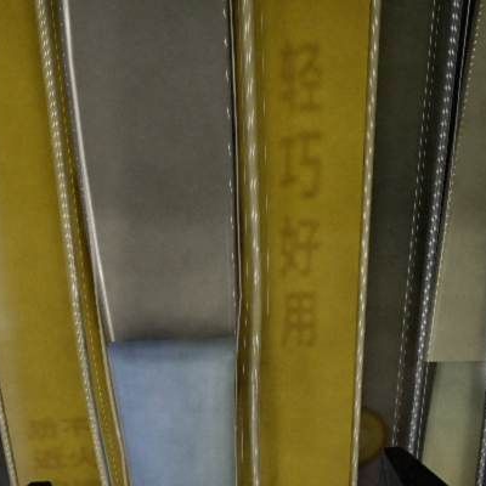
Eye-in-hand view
Q1. How far should I advance the hand so its fingertips are level with the surface at [384, 17]?
A1. 3.4 centimeters

Q2. What's the sideways correction so the jaws line up with the surface at [384, 17]?
A2. 2.6 centimeters to the right

Q3. In the photo, does the surface at [16, 408] appear to the left of the hand?
A3. yes

